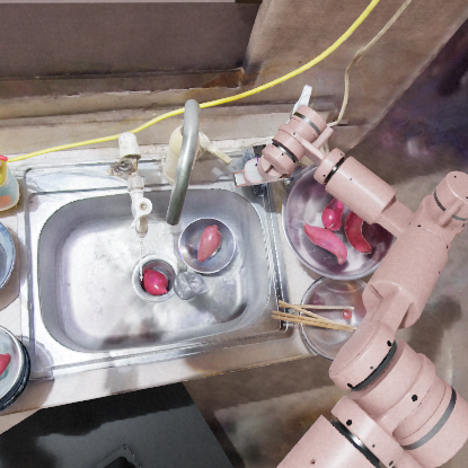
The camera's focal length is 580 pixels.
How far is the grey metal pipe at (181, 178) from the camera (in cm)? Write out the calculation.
Actual size ≈ 19.1 cm
Edge pixels: (173, 225), (195, 100)
Size in the image = sqrt((195 - 173)^2 + (225 - 100)^2) = 127 px
Distance = focal length * actual size / size in the image = 580 * 19.1 / 127 = 87.2 cm
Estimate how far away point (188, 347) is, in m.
1.140
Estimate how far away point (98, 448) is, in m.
1.487
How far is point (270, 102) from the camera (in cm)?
122.9
